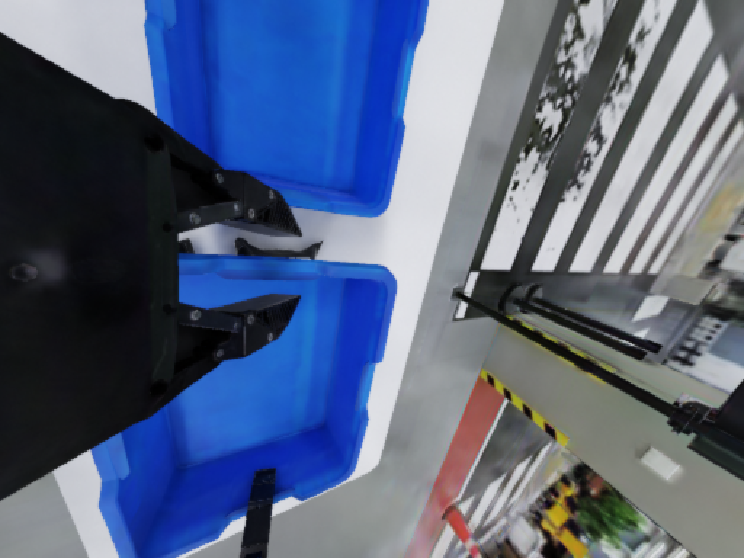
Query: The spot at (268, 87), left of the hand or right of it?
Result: left
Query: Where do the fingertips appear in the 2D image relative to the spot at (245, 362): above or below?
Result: above
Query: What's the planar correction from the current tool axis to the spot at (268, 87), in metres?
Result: left 0.063 m, up 0.209 m
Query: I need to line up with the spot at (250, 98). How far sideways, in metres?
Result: left 0.081 m
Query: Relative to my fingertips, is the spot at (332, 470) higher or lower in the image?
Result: lower
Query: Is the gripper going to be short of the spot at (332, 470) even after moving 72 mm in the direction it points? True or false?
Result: true
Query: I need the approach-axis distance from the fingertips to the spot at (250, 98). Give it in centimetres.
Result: approx. 7.8 cm
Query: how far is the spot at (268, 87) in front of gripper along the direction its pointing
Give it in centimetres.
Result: approx. 8.4 cm
